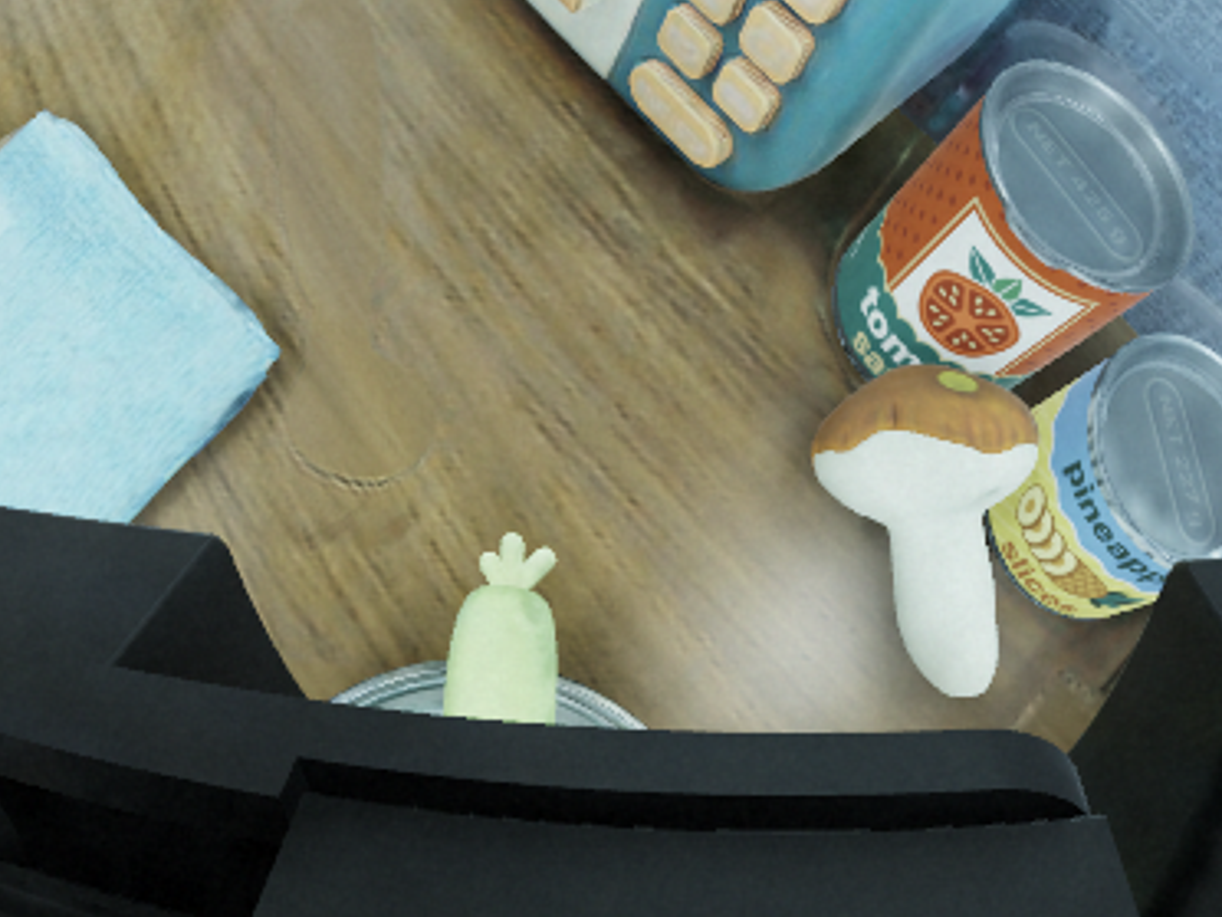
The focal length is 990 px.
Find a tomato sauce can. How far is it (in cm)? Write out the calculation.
Pixel: (1088, 202)
Edge pixels: (917, 171), (1098, 328)
Apparent span = √((1098 - 917)² + (328 - 171)²) = 240 px
Real span ≈ 6.2 cm
Distance from the camera = focal length · real span / apparent span = 990 · 6.2 / 240 = 25.6 cm
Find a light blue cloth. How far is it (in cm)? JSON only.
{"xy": [11, 274], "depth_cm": 20.3}
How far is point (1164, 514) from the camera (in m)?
0.24
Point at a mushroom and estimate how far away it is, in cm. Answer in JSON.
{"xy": [950, 471], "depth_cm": 23.1}
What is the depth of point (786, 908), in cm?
2.8
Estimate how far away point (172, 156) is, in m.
0.24
